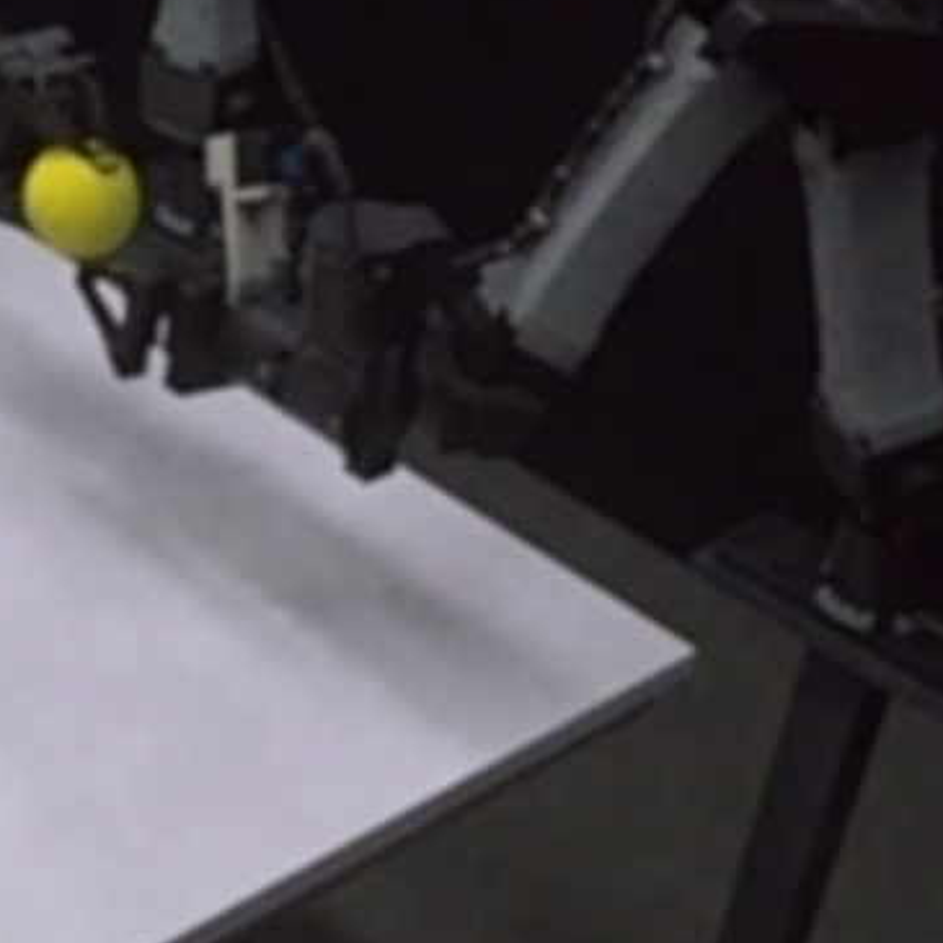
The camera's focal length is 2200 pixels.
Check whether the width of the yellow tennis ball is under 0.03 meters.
no
